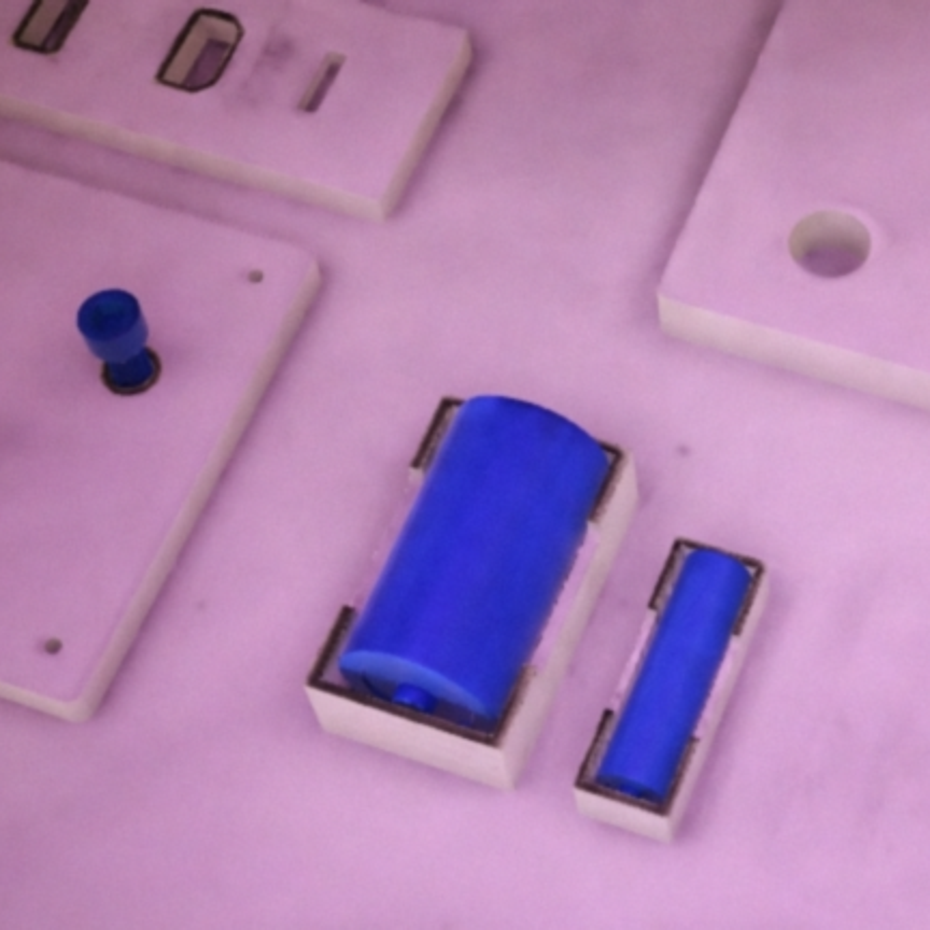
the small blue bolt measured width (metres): 0.012
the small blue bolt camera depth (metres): 0.466
